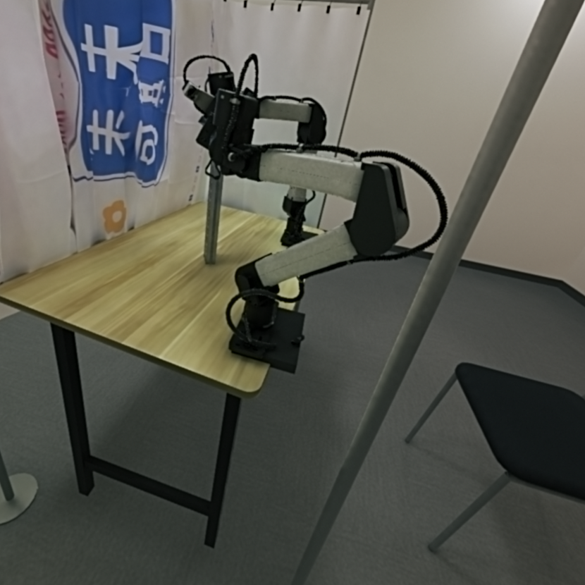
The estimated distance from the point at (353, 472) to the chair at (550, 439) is 0.854 m.
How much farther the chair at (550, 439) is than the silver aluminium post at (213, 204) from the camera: 0.224 m.
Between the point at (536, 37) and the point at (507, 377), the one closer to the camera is the point at (536, 37).
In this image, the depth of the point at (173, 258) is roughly 0.888 m.
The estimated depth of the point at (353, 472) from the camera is 0.468 m.
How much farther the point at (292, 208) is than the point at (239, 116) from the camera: 0.619 m.
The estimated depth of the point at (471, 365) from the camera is 1.253 m.
